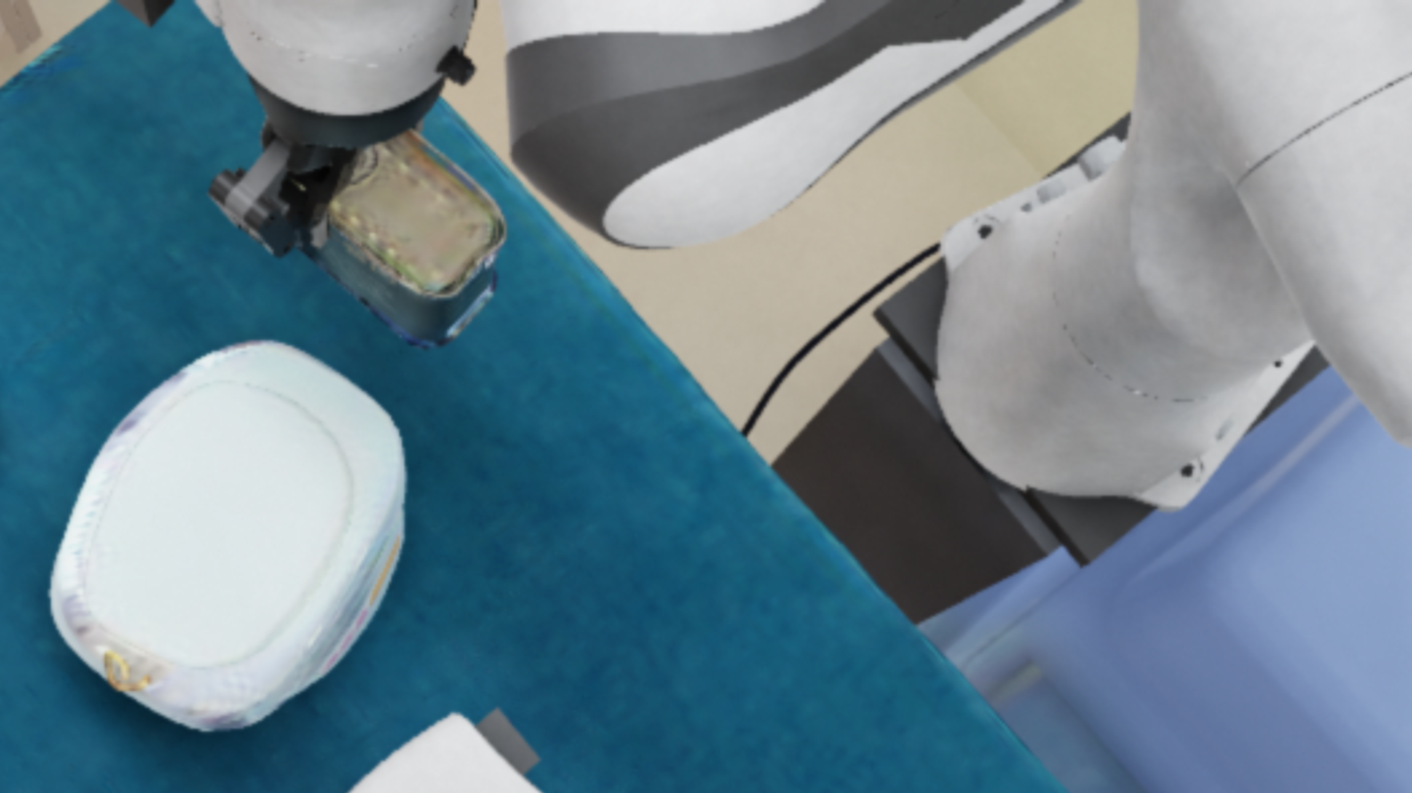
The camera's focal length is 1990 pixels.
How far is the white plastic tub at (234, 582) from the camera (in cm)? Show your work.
True span ≈ 17.5 cm
Opposite edges: (140, 701), (331, 367)
Apparent span = √((331 - 140)² + (701 - 367)²) = 385 px
Depth = focal length × true span / apparent span = 1990 × 17.5 / 385 = 90.5 cm
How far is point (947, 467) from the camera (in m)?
1.06
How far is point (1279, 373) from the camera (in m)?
1.03
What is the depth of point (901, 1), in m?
0.50
